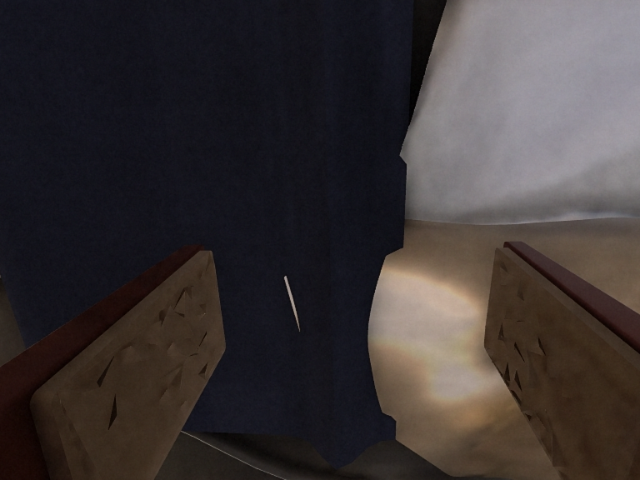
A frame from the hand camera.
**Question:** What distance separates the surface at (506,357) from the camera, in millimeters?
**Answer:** It's about 60 millimeters away.

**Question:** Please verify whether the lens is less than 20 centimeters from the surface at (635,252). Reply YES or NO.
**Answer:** YES

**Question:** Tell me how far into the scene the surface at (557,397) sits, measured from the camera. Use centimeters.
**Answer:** Looks like 4.5 centimeters.

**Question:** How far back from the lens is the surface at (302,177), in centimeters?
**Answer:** About 9.7 centimeters from the camera.

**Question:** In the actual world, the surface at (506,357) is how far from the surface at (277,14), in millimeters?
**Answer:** My estimate is 92 millimeters.

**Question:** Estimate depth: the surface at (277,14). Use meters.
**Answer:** About 0.089 meters from the camera.

